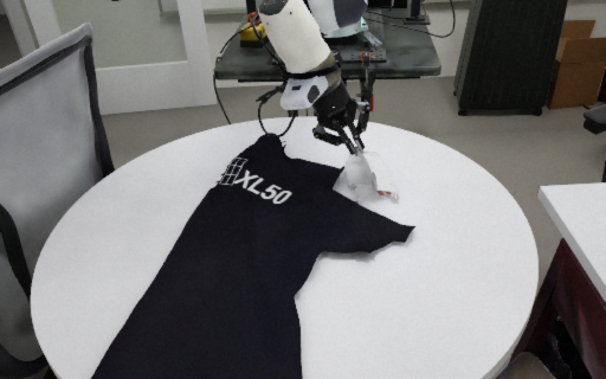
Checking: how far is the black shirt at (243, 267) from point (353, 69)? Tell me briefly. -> Roughly 68.3 cm.
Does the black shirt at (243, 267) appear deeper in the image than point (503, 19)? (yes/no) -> no
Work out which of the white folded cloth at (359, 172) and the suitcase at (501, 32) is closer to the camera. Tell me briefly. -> Going with the white folded cloth.
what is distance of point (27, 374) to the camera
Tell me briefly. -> Around 112.0 cm.
